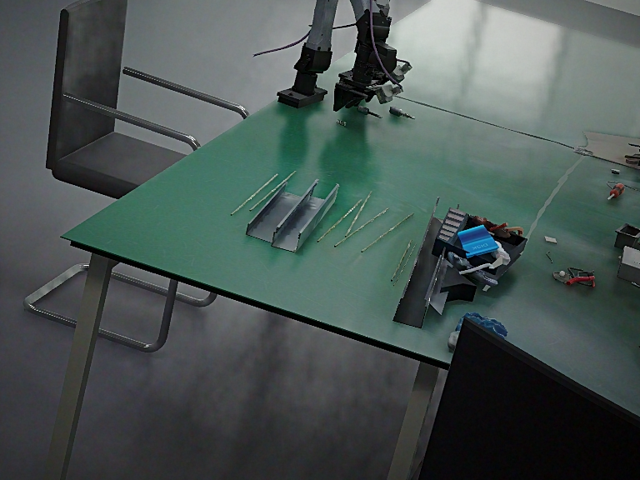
From the camera, how far is the blue box at (483, 244)?
[A] 424 cm
[B] 212 cm
[A] 424 cm
How far off is the grey channel profile at (298, 232) from whoever took this picture?
[A] 886 cm
[B] 424 cm
[B] 424 cm
What's the z-distance of the surface at (511, 237) from the camera?
[A] 302 cm
[B] 444 cm
[C] 650 cm
[B] 444 cm
